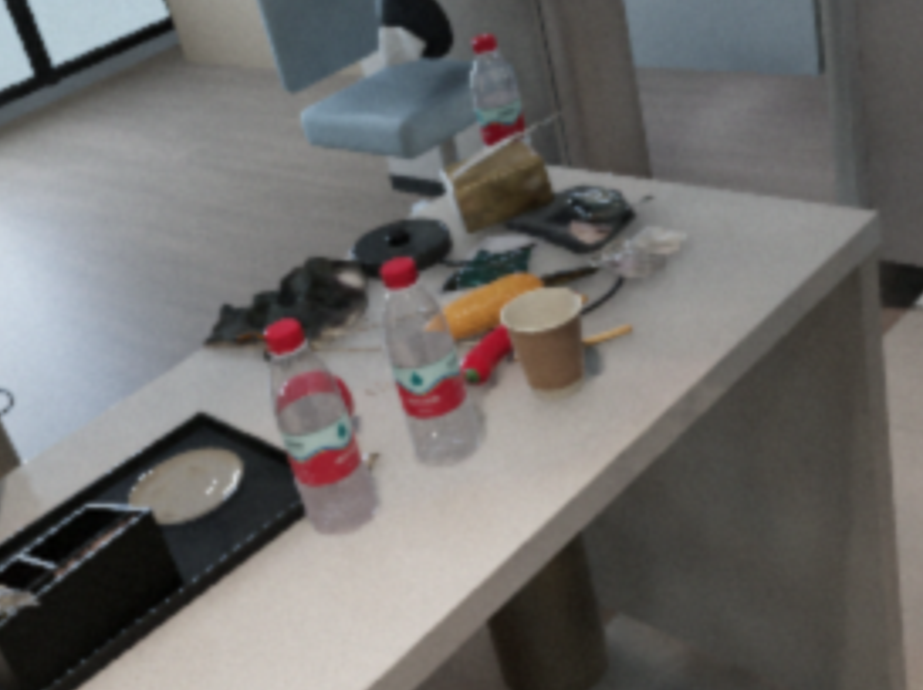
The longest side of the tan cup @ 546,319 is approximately 11.1cm.
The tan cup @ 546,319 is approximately 6.5cm in width.
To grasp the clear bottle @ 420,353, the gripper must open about 6.0cm.
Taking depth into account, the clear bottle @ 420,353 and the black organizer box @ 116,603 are 33.5cm apart.
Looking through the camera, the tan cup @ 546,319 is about 122.2cm away.
